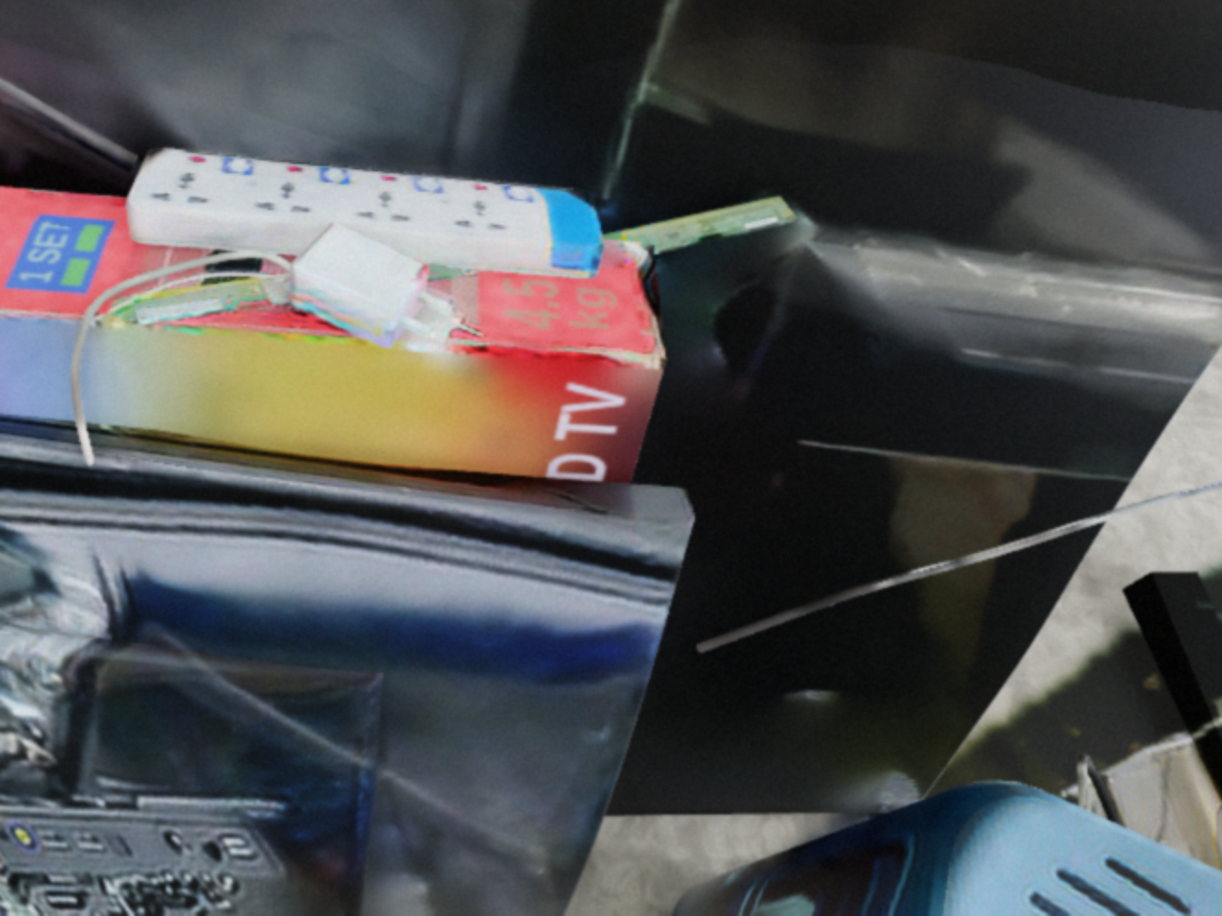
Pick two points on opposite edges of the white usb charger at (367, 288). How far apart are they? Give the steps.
Physical size ≈ 7.1 cm
Edges: (296, 256), (418, 311)
Apparent size = √((418 - 296)² + (311 - 256)²) = 134 px
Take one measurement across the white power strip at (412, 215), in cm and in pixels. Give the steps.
Physical size ≈ 27.1 cm
Edges: (129, 193), (600, 231)
Apparent size = √((600 - 129)² + (231 - 193)²) = 473 px
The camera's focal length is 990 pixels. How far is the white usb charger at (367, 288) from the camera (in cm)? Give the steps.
Distance from the camera = focal length · physical size / apparent size = 990 · 7.1 / 134 = 52.5 cm
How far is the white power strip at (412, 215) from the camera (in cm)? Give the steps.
Distance from the camera = focal length · physical size / apparent size = 990 · 27.1 / 473 = 56.7 cm
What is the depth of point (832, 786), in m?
1.15
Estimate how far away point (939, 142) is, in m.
0.68
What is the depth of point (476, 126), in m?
0.63
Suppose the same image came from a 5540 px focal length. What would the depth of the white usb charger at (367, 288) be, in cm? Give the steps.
Distance from the camera = focal length · physical size / apparent size = 5540 · 7.1 / 134 = 293.5 cm
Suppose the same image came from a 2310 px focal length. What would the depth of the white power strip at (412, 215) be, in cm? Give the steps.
Distance from the camera = focal length · physical size / apparent size = 2310 · 27.1 / 473 = 132.3 cm
